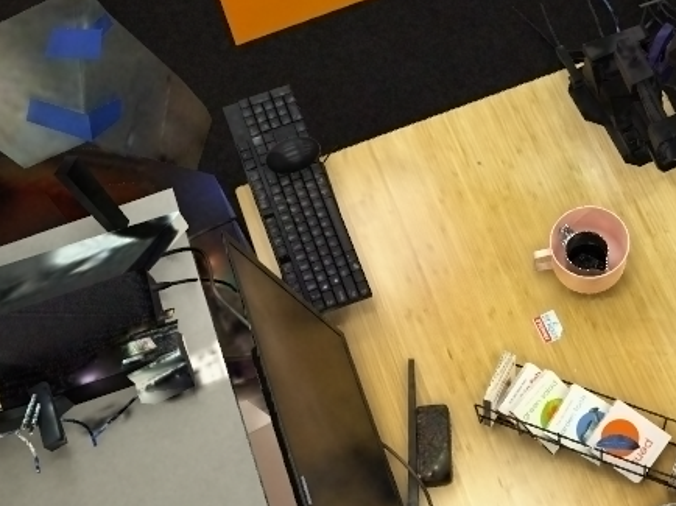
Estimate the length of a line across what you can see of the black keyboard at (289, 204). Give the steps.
Actual size ≈ 12.7 cm
Edges: (260, 216), (331, 188)
Size in pixels = √((331 - 260)² + (216 - 188)²) = 76 px
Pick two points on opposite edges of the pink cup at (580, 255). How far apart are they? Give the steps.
Actual size ≈ 13.8 cm
Edges: (565, 286), (605, 209)
Size in pixels = √((605 - 565)² + (286 - 209)²) = 87 px
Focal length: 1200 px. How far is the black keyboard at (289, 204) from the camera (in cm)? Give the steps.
Depth = focal length · actual size / size in pixels = 1200 · 12.7 / 76 = 200.5 cm
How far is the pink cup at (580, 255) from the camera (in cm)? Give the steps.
Depth = focal length · actual size / size in pixels = 1200 · 13.8 / 87 = 190.3 cm
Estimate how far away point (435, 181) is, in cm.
205.8
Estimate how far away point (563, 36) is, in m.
3.043
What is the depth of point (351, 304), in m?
1.984
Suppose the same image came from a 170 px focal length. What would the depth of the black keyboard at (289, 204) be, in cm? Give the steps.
Depth = focal length · actual size / size in pixels = 170 · 12.7 / 76 = 28.4 cm
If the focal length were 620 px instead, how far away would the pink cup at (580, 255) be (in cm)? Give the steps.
Depth = focal length · actual size / size in pixels = 620 · 13.8 / 87 = 98.3 cm
